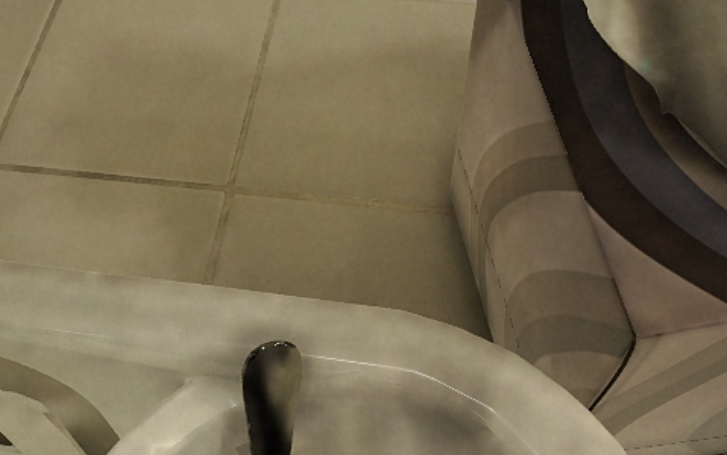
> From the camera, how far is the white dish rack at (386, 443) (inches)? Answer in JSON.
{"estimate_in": 7.8}
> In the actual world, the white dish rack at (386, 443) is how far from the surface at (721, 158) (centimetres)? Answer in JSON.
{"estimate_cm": 9.5}
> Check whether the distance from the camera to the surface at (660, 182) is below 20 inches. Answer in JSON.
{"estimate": true}
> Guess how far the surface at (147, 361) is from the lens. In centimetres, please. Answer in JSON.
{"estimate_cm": 18.4}
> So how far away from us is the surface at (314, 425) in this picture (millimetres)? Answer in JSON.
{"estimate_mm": 196}
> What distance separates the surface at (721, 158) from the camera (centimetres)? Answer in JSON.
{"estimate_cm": 17.9}
